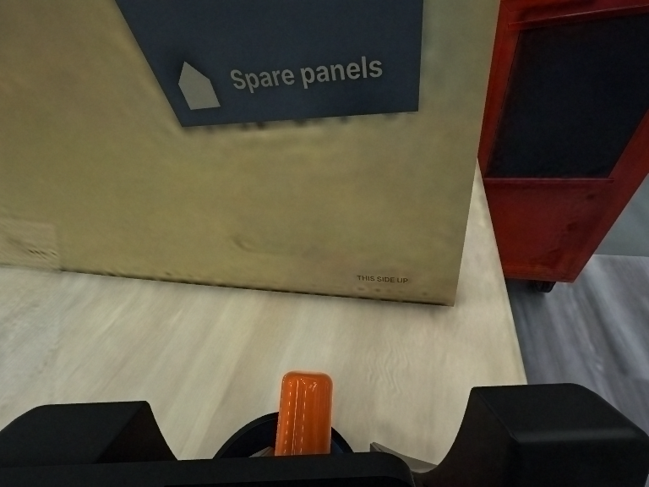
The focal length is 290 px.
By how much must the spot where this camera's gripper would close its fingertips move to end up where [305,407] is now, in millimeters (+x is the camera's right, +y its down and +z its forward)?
(-9, -15, 11)

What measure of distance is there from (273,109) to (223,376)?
22.6cm

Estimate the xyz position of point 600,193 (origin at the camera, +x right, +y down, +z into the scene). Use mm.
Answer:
(750, -137, 792)

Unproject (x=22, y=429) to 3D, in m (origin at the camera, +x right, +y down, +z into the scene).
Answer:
(-0.044, 0.027, 0.042)

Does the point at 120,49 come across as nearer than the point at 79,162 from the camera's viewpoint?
Yes

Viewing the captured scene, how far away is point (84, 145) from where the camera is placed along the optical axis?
22.5cm

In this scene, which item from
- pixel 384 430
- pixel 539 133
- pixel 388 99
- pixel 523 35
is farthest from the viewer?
pixel 539 133

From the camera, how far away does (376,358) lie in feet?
0.815

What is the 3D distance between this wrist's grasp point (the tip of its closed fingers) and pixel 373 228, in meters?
0.144

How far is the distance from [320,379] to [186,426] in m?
0.157

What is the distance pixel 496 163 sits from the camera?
79.8 centimetres

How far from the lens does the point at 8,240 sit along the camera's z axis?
0.380 meters

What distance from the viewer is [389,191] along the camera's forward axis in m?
0.195

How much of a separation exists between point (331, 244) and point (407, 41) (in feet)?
0.487

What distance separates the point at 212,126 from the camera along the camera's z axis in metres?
0.189

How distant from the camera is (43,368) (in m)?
0.301

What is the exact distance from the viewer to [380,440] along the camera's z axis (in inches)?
8.15

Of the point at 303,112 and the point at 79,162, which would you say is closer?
the point at 303,112

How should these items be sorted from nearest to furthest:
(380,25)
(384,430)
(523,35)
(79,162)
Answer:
(380,25), (384,430), (79,162), (523,35)

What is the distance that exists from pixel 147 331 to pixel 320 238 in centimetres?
22.2

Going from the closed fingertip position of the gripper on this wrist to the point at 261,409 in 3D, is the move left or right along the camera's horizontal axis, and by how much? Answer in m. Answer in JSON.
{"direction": "left", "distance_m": 0.050}

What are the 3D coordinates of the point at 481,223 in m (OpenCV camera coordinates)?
(0.182, -0.023, 0.338)

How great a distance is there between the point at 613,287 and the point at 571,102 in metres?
0.894

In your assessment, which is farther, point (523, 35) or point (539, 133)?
point (539, 133)

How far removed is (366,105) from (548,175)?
86.3cm

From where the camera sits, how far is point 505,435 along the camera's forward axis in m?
0.040

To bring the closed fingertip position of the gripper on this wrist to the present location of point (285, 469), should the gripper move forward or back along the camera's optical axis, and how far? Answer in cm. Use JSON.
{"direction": "back", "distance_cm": 10.2}
